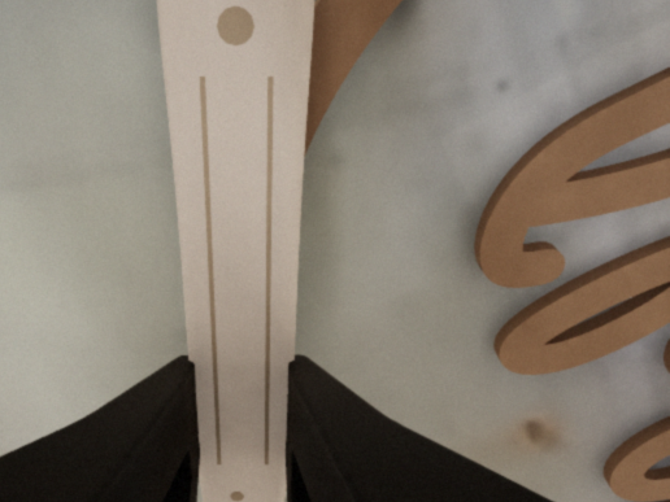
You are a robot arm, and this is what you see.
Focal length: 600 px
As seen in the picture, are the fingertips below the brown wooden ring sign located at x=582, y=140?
Yes.
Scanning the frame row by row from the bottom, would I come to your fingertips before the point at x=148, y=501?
No.
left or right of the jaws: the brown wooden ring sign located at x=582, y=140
Hmm, right.
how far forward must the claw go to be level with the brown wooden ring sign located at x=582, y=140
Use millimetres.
20 mm or so.
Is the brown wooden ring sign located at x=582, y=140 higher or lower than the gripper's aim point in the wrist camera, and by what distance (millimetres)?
Nudge it 34 mm up.
